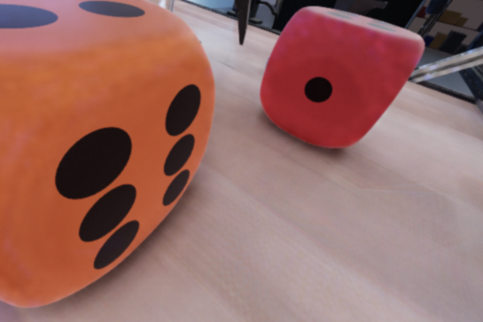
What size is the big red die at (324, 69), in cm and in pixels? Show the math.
Actual size ≈ 7.7 cm
Opposite edges: (274, 44), (391, 103)
Size in pixels = √((391 − 274)² + (103 − 44)²) = 131 px
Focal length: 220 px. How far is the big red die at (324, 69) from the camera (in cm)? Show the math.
Distance = focal length × actual size / size in pixels = 220 × 7.7 / 131 = 12.9 cm
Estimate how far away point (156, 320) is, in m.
0.074
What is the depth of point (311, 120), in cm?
15.3
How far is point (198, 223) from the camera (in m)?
0.103
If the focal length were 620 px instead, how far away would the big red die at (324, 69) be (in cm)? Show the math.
Distance = focal length × actual size / size in pixels = 620 × 7.7 / 131 = 36.4 cm
